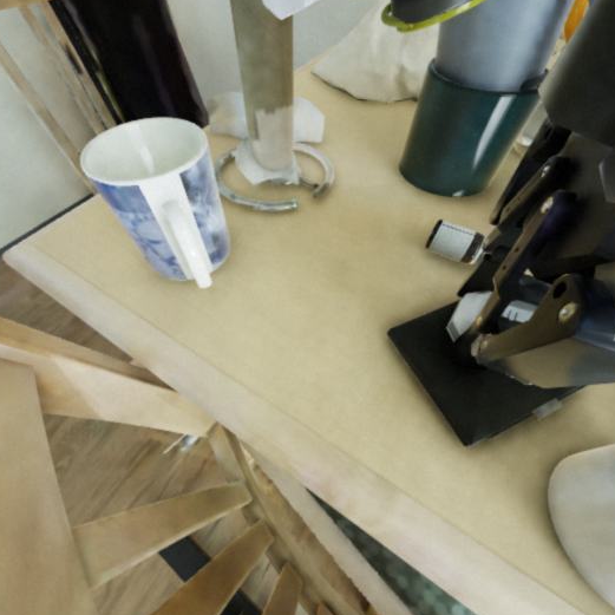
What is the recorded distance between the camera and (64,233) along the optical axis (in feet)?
0.858

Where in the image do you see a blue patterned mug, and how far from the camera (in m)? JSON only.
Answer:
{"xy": [185, 231], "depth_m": 0.164}

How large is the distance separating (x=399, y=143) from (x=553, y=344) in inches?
13.72

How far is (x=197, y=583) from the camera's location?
15.5 centimetres

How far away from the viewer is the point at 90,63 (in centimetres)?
70.4

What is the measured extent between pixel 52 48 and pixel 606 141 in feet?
3.396

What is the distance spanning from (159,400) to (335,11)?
0.987 m

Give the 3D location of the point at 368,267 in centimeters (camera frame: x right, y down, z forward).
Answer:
(5.0, -3.4, 24.7)

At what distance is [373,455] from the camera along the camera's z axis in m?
0.167

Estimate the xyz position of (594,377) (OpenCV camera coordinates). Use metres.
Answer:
(0.090, 0.022, 0.097)

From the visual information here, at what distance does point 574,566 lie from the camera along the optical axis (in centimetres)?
14.5

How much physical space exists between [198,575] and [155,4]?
114.1cm

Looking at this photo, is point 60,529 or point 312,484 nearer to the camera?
point 60,529

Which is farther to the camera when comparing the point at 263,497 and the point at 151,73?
the point at 151,73

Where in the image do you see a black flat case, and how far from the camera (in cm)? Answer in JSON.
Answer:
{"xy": [427, 335], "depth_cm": 19.3}

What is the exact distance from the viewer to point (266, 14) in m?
0.199

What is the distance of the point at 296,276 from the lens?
23.9cm

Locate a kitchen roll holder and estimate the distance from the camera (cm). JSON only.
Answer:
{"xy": [228, 154], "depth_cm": 32.9}

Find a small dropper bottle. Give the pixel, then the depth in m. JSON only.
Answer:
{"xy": [469, 244], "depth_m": 0.232}

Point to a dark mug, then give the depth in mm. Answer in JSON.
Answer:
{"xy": [439, 139], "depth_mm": 267}

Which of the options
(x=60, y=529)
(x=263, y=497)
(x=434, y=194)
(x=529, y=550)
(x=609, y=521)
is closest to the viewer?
(x=60, y=529)

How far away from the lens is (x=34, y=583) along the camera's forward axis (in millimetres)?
85
